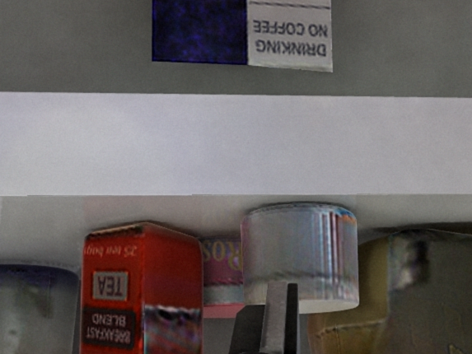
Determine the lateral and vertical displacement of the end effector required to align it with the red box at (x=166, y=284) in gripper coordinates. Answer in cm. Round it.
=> left: 9 cm / down: 4 cm
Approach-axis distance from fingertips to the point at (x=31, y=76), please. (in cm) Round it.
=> approx. 30 cm
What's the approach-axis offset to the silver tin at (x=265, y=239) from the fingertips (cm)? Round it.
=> approx. 8 cm
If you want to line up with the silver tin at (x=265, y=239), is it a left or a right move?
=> left
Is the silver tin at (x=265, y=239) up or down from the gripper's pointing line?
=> down
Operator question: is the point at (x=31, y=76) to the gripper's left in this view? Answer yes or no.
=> yes
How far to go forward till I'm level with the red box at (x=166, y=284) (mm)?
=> approx. 93 mm
